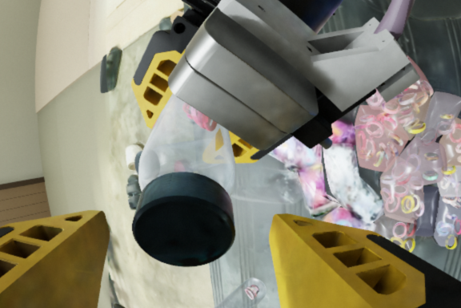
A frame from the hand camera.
claw tip to the surface at (259, 152) distance	8.6 centimetres
gripper-frame in-plane gripper move to the surface at (315, 25)	Right by 7.1 centimetres, then up by 7.2 centimetres
the surface at (362, 194) lateral offset from the fingertips	Right by 18.7 centimetres
the surface at (362, 194) forward separation from fingertips along the gripper's pointing direction	12.6 centimetres
